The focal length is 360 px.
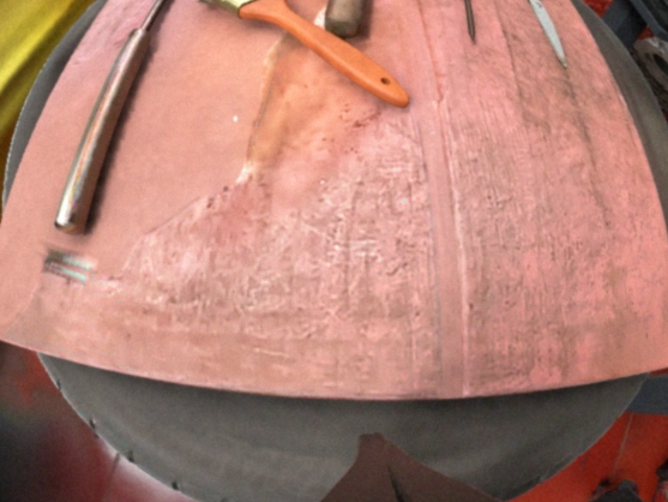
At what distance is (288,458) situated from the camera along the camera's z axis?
5.58 inches

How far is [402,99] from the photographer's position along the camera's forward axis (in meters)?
0.172

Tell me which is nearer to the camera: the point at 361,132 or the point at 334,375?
the point at 334,375

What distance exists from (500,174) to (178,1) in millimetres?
267

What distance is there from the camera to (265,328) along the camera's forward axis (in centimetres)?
14.7

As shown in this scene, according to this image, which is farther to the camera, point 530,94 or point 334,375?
point 530,94

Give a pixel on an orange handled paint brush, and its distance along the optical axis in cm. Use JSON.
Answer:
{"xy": [272, 7], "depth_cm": 18.7}

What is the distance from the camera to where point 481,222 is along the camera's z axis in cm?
16.1

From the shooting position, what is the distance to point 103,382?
0.146 meters

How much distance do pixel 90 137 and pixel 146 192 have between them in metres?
0.050

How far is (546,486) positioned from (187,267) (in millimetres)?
456

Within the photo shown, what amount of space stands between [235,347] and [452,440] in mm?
109

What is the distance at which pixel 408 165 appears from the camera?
170 mm

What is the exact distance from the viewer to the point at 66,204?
146 mm

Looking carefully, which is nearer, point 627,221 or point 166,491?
point 627,221

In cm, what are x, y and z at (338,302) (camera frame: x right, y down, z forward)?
(0.2, 2.2, 15.1)

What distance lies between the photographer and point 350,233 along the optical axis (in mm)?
159

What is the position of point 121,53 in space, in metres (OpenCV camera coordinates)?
(-0.137, -0.127, 0.177)
